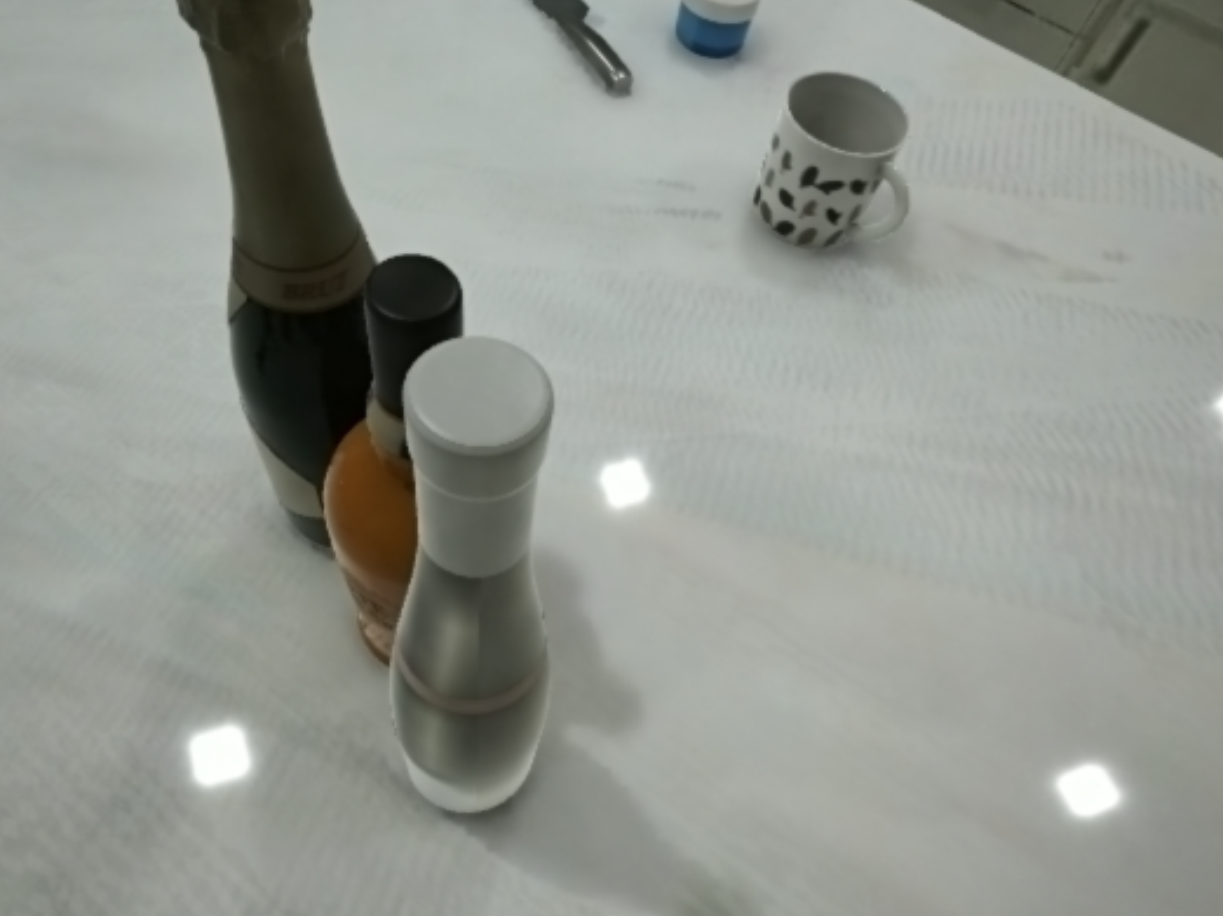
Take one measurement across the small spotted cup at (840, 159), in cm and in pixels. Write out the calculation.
Physical size ≈ 9.8 cm
Opposite edges: (762, 159), (896, 159)
Apparent size = 896 - 762 = 134 px
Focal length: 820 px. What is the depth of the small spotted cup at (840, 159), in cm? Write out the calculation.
Depth = focal length * physical size / apparent size = 820 * 9.8 / 134 = 60.0 cm
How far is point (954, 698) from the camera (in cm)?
49.2
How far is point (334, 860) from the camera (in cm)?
40.9
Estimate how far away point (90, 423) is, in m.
0.507
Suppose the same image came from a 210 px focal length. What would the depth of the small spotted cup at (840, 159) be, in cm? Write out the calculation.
Depth = focal length * physical size / apparent size = 210 * 9.8 / 134 = 15.4 cm
